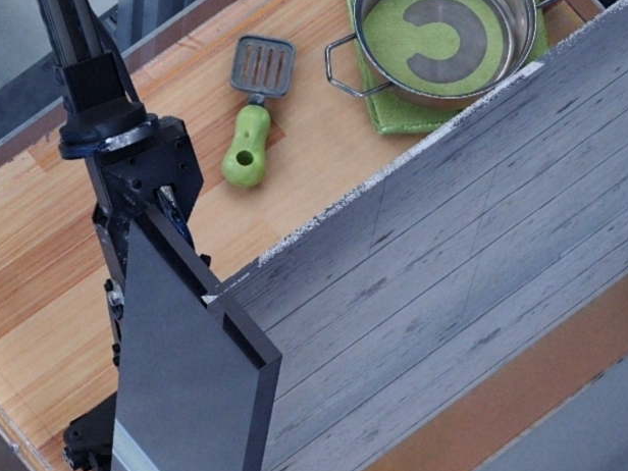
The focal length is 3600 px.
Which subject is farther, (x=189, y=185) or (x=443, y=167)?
(x=189, y=185)

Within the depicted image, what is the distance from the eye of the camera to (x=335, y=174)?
6.422 ft

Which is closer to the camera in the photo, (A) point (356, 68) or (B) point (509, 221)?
(B) point (509, 221)

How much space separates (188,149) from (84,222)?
0.849ft

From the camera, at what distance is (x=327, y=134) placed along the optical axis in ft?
6.453

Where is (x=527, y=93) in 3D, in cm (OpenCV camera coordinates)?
(9.1, -6.1, 154.0)

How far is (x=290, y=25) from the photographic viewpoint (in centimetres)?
199.2

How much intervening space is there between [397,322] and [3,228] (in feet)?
1.031

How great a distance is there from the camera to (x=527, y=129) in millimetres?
1586

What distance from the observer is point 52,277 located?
1921 mm

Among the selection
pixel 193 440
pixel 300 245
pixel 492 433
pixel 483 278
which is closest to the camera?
pixel 300 245

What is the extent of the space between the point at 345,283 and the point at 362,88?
41.0cm

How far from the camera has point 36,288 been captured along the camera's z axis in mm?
1918

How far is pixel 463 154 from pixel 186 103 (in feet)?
1.453

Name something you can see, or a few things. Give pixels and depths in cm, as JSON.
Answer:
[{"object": "green cloth", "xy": [394, 35], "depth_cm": 198.4}, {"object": "spatula", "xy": [239, 169], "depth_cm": 193.3}]

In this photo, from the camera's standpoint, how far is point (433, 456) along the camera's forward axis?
189.7cm

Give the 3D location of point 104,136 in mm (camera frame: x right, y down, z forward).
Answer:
(-97, -46, 1671)

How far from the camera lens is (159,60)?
6.486 ft
